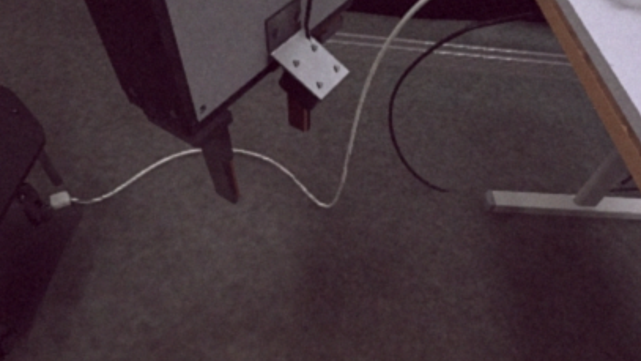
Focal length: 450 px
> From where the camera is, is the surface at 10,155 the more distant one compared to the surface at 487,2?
no
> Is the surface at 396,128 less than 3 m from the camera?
yes
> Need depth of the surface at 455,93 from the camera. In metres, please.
1.45
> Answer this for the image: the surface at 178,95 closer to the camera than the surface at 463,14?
yes
